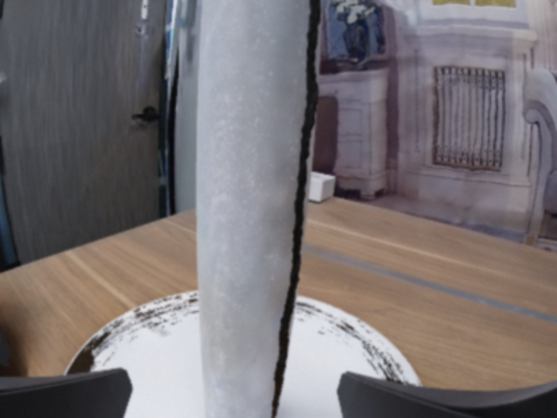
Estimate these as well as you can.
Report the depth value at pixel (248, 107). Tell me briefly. Roughly 0.100 m.
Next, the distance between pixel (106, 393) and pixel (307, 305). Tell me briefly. Around 0.247 m, point to point.
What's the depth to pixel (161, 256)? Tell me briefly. Depth: 0.400 m.
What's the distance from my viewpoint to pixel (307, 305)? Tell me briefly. About 0.309 m.
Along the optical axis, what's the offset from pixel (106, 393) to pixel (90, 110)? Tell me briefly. About 1.298 m further away.
